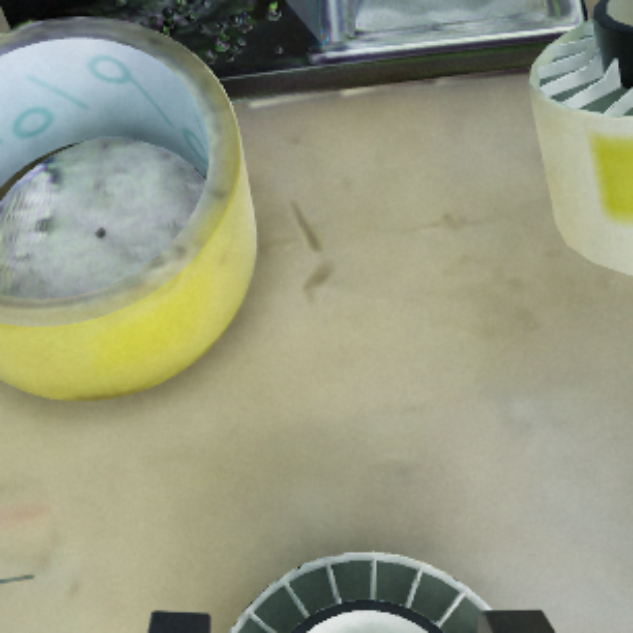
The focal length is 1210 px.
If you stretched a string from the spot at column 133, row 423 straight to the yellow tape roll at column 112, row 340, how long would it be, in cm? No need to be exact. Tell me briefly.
approx 4 cm
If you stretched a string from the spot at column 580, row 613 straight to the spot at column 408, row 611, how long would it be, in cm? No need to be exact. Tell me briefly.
approx 6 cm
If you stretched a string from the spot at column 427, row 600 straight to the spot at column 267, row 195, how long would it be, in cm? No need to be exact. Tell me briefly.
approx 13 cm
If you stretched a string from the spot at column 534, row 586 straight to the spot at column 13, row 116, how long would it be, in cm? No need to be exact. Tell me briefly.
approx 18 cm
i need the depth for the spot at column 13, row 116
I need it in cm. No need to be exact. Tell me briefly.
Roughly 33 cm from the viewpoint.
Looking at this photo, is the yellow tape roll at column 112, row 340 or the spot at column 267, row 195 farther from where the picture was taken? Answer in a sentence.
The spot at column 267, row 195 is the farther one.
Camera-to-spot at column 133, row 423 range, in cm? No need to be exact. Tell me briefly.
About 31 cm.
